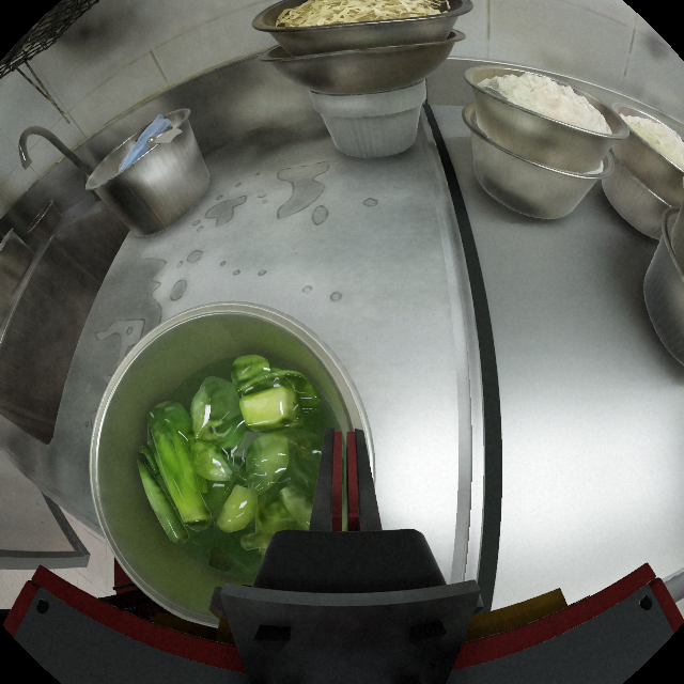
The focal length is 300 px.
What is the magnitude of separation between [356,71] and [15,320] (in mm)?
948

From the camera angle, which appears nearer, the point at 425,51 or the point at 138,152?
the point at 425,51

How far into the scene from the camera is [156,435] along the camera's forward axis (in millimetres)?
153

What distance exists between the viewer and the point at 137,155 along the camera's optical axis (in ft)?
0.972

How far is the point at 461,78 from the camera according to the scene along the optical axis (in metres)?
0.354

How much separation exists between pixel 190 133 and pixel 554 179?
1.485ft

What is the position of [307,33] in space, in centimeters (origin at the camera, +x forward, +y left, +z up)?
(16.8, 3.1, 27.1)

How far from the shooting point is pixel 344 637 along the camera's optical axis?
2.2 cm

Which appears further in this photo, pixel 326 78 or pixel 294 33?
pixel 326 78

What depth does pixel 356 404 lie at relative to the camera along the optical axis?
0.119m

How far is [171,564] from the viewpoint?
0.120 m

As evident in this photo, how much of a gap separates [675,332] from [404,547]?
0.317 metres

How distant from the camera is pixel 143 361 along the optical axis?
0.157 meters

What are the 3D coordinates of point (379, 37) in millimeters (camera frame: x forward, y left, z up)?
(167, -33, 262)

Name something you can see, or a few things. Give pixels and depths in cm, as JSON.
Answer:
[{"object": "dark metal bowl", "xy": [356, 74], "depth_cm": 21.7}, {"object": "white tub", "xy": [392, 114], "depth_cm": 28.9}]

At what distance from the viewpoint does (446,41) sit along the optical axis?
0.580 feet

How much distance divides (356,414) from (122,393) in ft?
0.473

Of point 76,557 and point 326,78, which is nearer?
point 326,78
